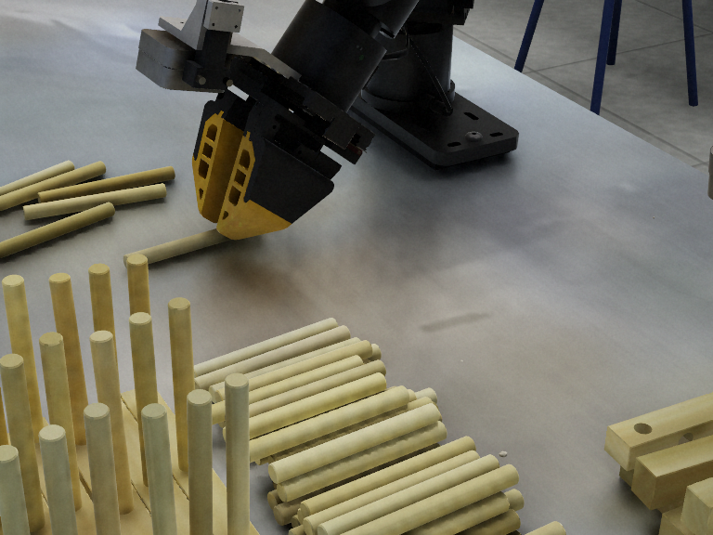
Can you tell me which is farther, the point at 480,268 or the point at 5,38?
the point at 5,38

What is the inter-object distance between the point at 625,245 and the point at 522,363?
0.15 m

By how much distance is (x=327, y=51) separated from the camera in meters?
0.70

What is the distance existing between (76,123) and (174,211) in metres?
0.16

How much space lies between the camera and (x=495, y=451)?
0.58m

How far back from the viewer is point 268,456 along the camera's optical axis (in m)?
0.55

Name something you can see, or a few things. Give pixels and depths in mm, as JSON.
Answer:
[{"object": "dowel", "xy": [302, 461], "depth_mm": 535}]

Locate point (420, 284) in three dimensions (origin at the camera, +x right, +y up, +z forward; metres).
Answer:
(0.037, -0.010, 0.712)

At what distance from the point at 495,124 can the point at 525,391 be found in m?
0.30

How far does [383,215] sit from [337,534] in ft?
1.09

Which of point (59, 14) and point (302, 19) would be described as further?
point (59, 14)

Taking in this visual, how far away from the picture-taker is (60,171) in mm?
820

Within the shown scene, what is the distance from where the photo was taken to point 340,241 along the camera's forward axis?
2.477ft

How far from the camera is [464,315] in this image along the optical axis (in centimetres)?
68.4

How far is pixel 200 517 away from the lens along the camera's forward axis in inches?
18.83

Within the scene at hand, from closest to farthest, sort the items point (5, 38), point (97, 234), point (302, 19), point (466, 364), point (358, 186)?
point (466, 364), point (302, 19), point (97, 234), point (358, 186), point (5, 38)

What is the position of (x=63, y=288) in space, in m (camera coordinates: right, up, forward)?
(-0.125, -0.009, 0.522)

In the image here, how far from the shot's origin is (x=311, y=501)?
0.51m
